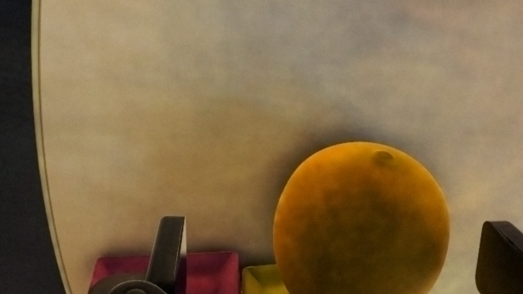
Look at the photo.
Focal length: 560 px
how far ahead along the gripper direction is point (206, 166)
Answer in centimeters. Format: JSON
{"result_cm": 3.1}

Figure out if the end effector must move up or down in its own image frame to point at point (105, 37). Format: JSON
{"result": "up"}

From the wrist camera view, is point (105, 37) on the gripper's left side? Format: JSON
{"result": true}

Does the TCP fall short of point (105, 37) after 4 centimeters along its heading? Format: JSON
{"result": false}

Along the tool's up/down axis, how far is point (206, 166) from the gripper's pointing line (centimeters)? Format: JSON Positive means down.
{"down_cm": -0.9}

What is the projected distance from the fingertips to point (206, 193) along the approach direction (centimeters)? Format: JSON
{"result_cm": 3.5}

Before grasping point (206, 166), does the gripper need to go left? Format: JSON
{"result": true}

